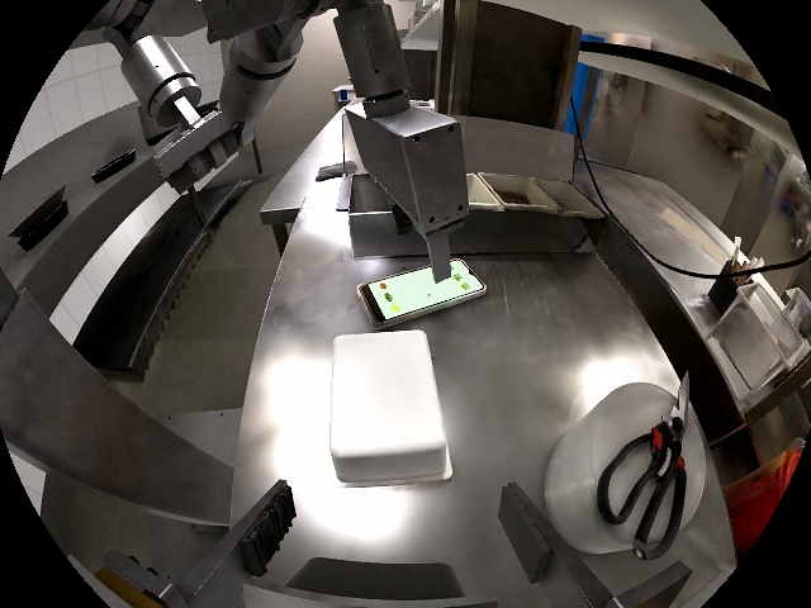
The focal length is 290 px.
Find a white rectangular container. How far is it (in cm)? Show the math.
Position in the image: (399, 375)
Opposite edges: (329, 413), (440, 405)
Apparent size = √((440 - 329)² + (413 - 405)²) = 111 px
Physical size ≈ 8.3 cm
Distance = focal length × physical size / apparent size = 290 × 8.3 / 111 = 21.7 cm
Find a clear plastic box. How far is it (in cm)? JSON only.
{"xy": [731, 346], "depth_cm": 26.6}
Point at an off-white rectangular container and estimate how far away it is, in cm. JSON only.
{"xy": [554, 188], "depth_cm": 51.5}
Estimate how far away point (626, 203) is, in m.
0.71
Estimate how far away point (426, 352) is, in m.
0.24
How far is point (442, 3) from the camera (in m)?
0.32
